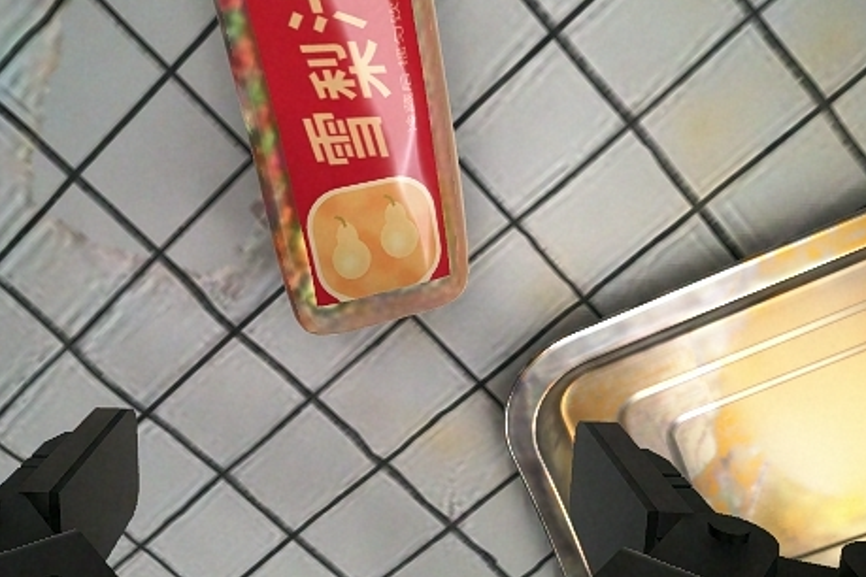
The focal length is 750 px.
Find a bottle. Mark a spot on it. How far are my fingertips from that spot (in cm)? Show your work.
Where the fingertips would meet: pixel (353, 447), depth ≈ 15.3 cm
Bottle: pixel (319, 144), depth ≈ 20.3 cm
Forward = object depth - fingertip depth = 20.3 - 15.3 = 5.0 cm
Right of the fingertips ≈ -0.8 cm
Down from the fingertips ≈ -7.0 cm
Distance = sqrt(forward^2 + right^2 + down^2) = sqrt(5.0^2 + (-0.8)^2 + (-7.0)^2) = 8.6 cm
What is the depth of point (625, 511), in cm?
11.6
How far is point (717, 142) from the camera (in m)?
0.242
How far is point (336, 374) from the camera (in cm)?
27.0
